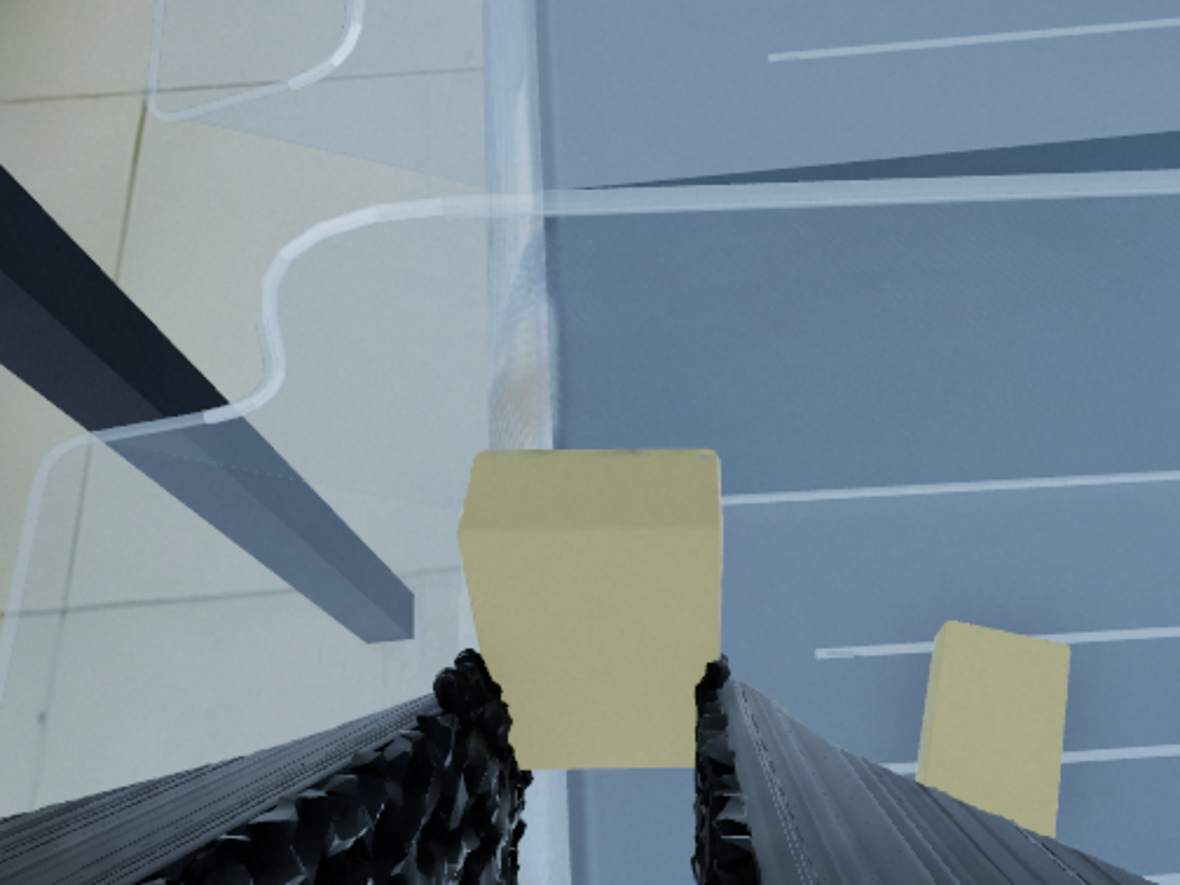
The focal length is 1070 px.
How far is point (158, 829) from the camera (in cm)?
4.8
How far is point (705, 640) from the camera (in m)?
0.090
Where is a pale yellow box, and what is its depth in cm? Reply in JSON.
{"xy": [637, 527], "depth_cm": 8.3}
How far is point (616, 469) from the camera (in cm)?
8.8
